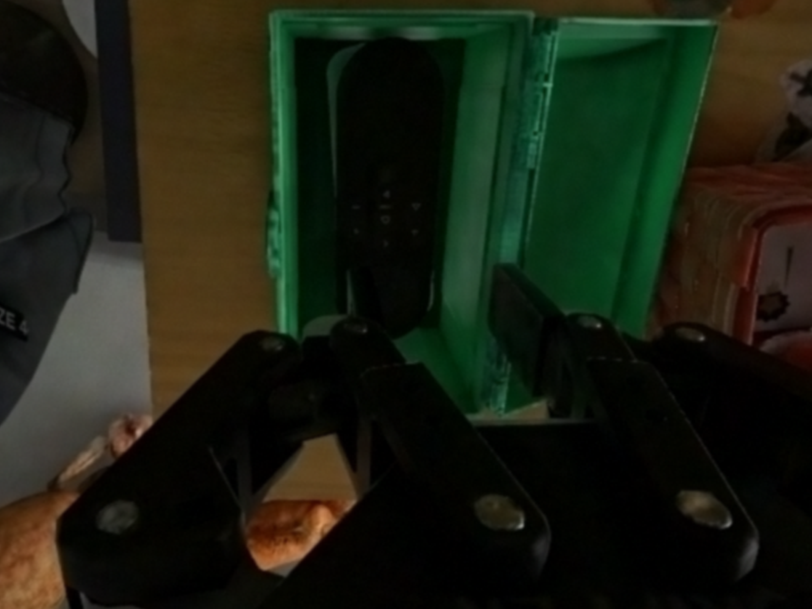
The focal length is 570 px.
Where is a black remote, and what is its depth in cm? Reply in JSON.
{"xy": [380, 175], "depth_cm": 20.6}
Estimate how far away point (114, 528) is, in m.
0.07
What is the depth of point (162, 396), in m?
0.27
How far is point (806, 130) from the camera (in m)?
0.23
